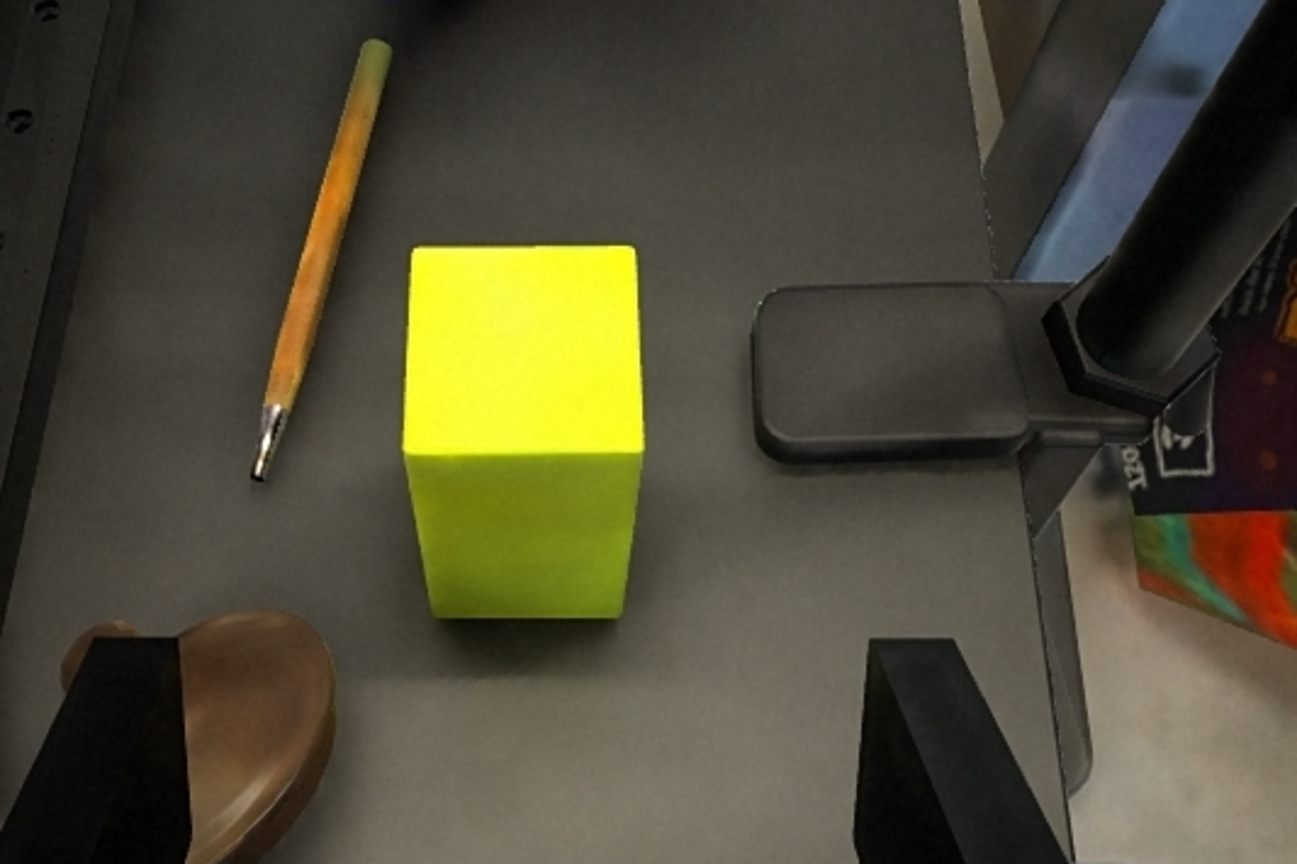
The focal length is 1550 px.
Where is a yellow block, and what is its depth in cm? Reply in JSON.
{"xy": [558, 468], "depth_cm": 18.9}
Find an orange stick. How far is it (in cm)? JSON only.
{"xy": [266, 444], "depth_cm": 24.8}
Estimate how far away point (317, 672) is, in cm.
20.7
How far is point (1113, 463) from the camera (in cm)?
102.1
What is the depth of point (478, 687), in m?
0.23
